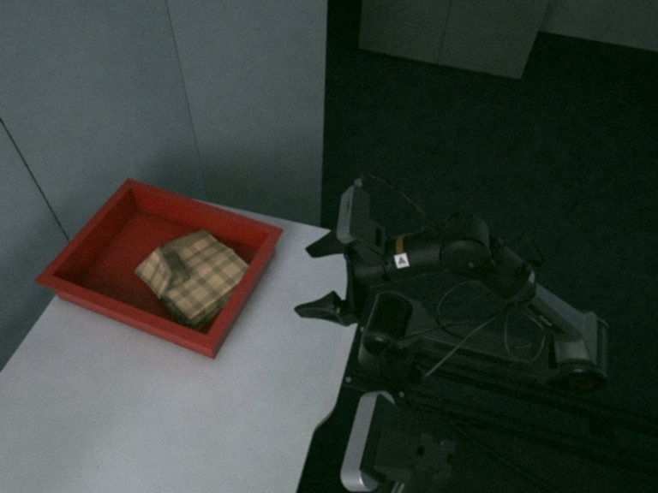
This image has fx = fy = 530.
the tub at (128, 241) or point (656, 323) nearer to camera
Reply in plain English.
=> The tub at (128, 241), by the look of it.
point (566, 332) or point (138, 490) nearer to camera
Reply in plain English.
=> Point (566, 332), by the look of it.
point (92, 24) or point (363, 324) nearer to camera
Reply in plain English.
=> Point (92, 24), by the look of it.
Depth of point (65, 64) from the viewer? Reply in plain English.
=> Looks like 100.5 cm.
